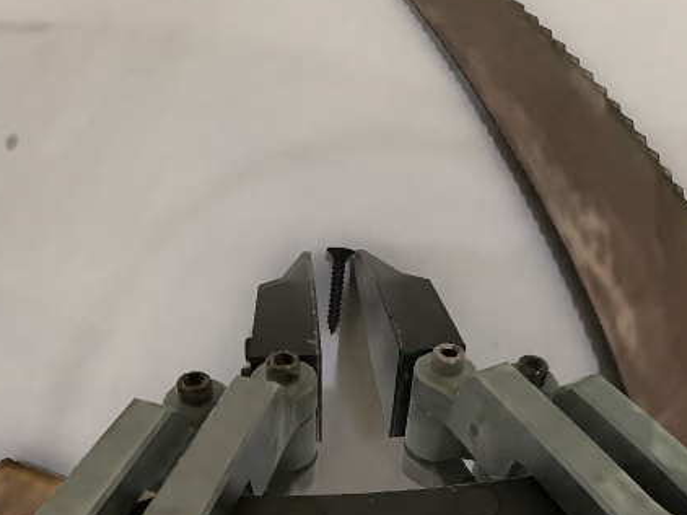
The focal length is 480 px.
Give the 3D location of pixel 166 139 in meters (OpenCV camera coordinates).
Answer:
(-0.056, -0.039, 0.146)

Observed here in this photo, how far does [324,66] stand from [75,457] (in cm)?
14.9

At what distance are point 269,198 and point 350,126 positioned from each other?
3.6 cm

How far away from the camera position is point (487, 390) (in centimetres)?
5.7

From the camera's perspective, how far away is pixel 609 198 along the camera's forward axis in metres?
0.145

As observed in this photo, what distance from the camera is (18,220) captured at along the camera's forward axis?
0.134 metres

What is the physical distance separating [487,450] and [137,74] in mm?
160

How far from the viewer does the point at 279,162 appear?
5.74 inches

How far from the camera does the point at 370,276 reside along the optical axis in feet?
0.357

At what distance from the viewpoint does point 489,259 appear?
0.142m

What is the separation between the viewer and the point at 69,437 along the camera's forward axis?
0.116m

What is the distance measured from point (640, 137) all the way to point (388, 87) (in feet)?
0.322

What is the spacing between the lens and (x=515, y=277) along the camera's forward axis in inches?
5.56

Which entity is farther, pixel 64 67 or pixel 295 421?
pixel 64 67

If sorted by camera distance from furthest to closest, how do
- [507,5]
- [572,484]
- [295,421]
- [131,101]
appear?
[507,5] → [131,101] → [295,421] → [572,484]

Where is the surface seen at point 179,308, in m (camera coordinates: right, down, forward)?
(-0.046, 0.014, 0.130)

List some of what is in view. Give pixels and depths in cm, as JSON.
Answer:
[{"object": "black screw", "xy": [332, 316], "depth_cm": 13.0}]

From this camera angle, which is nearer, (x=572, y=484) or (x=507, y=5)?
(x=572, y=484)
